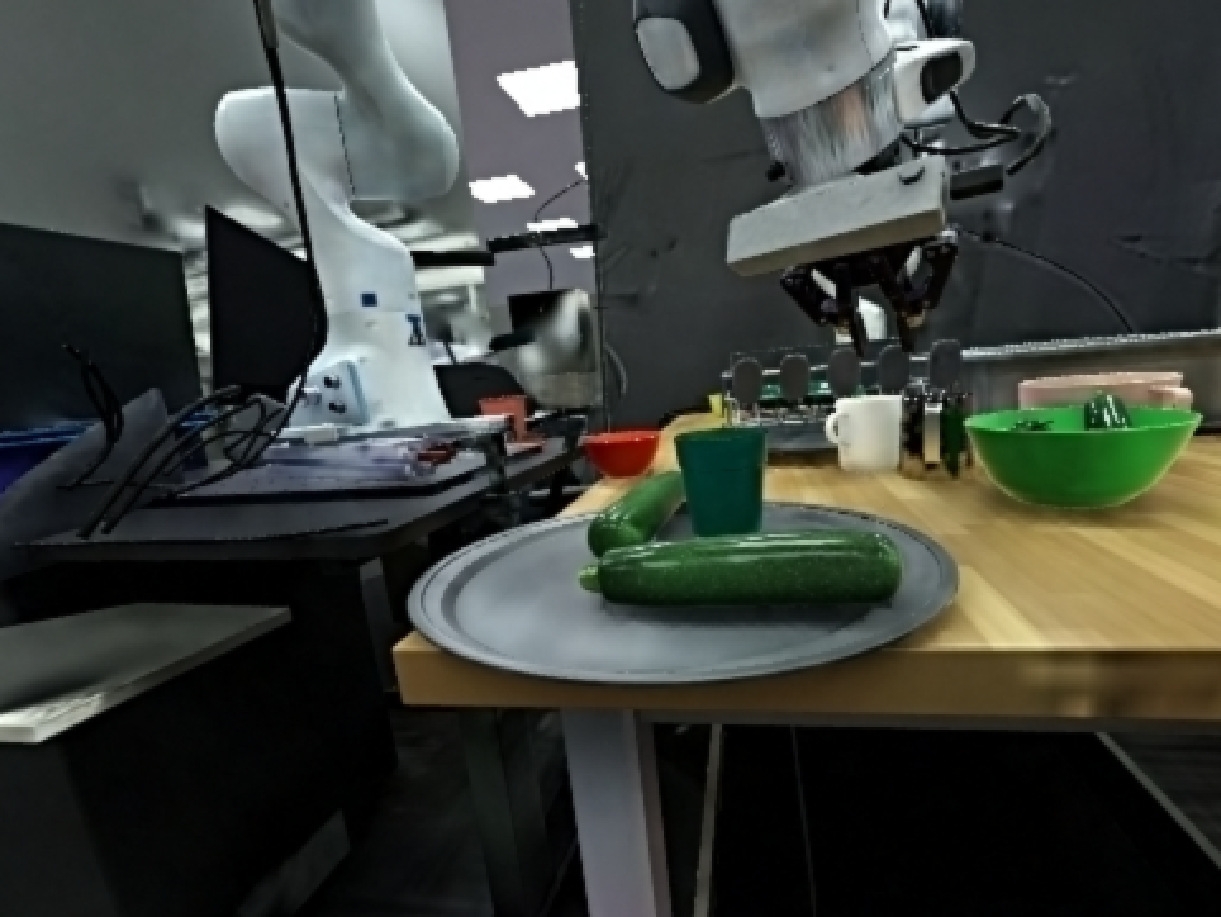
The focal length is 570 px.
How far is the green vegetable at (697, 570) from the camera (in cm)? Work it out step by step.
True size ~ 18.0 cm
Edges: (580, 574), (904, 565)
Size in the image = sqrt((904 - 580)**2 + (574 - 565)**2) = 324 px
Distance from the camera = focal length * true size / size in the image = 570 * 18.0 / 324 = 31.7 cm
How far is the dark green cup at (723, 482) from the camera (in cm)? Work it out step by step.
True size ~ 6.3 cm
Edges: (683, 482), (764, 482)
Size in the image = 764 - 683 = 81 px
Distance from the camera = focal length * true size / size in the image = 570 * 6.3 / 81 = 44.3 cm
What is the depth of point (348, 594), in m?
1.186
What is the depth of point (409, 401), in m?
0.709
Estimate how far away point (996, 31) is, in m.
1.521
